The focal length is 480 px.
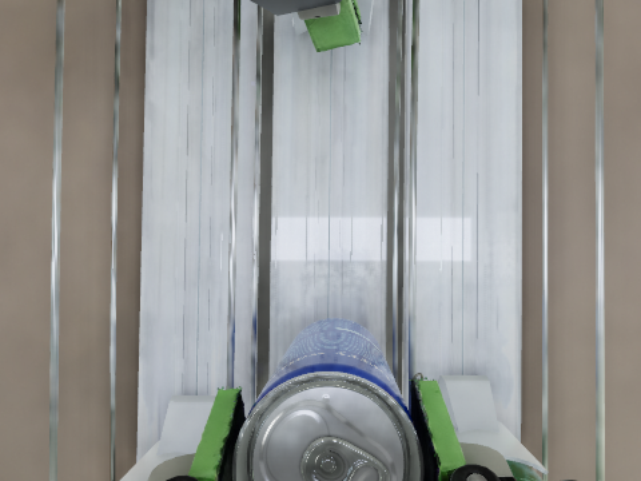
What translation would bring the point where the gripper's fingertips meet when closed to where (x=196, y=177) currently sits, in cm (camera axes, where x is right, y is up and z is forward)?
(-7.3, 9.1, 11.5)

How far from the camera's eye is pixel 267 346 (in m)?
0.280

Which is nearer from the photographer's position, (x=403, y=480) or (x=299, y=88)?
(x=403, y=480)

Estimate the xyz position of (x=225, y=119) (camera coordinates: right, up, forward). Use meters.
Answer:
(-0.054, 0.069, 0.276)

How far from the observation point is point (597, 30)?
7.76 inches

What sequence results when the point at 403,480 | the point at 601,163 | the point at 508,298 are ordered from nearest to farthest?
1. the point at 403,480
2. the point at 601,163
3. the point at 508,298

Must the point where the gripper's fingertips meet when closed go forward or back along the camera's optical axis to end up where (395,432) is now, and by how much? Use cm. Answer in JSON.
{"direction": "back", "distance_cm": 2.8}

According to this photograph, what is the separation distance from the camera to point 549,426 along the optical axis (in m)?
0.274

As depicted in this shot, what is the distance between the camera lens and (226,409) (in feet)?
0.474

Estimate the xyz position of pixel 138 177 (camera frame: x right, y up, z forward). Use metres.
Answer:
(-0.107, 0.037, 0.287)

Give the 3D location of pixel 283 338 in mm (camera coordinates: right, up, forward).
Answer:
(-20, -55, 272)

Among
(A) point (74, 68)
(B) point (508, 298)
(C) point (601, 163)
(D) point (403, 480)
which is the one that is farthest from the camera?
(A) point (74, 68)

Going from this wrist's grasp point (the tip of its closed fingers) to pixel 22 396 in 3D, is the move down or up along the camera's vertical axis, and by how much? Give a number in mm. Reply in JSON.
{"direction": "down", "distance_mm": 35}

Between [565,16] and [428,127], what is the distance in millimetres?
108

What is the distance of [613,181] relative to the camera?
27.6 cm

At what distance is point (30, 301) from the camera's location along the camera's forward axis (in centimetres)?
28.7

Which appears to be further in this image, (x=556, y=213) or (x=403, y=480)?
(x=556, y=213)

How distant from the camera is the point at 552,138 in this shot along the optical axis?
0.278m

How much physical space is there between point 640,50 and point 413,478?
0.923 ft

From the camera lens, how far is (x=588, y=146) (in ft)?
0.909

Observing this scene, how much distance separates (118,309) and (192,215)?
7.1cm

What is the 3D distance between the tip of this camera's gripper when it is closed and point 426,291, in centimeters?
12.5

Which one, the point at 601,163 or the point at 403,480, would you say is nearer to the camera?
the point at 403,480

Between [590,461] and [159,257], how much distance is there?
27.3 cm

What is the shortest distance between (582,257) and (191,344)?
230 mm

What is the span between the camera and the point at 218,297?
10.75 inches

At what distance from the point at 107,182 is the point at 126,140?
27mm
